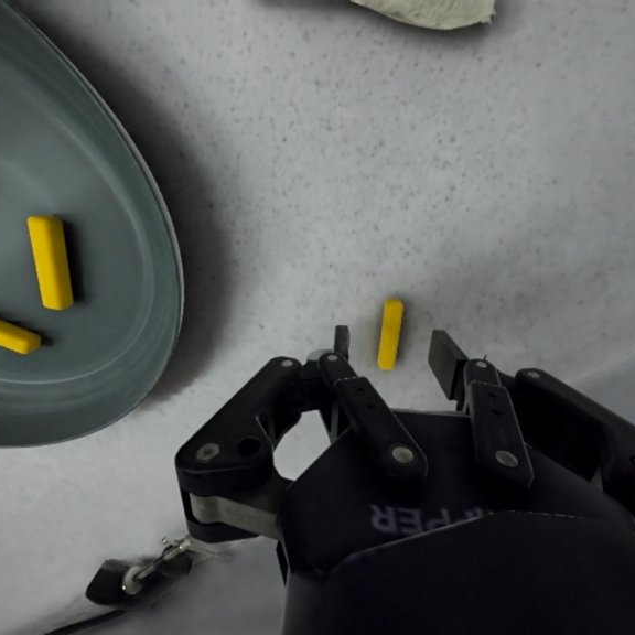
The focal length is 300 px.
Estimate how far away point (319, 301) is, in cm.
20.0
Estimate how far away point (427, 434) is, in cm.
8.8
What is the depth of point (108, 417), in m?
0.190
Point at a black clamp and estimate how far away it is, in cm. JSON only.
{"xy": [162, 576], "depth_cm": 28.9}
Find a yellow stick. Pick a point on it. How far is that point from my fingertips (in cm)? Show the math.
Where the fingertips would meet: pixel (388, 340), depth ≈ 17.2 cm
Yellow stick: pixel (390, 338), depth ≈ 20.3 cm
Ahead = object depth - fingertip depth = 20.3 - 17.2 = 3.1 cm
Right of the fingertips ≈ 0.7 cm
Down from the fingertips ≈ 0.1 cm
Total distance = √(ahead² + right² + down²) = √(3.1² + 0.7² + 0.1²) = 3.2 cm
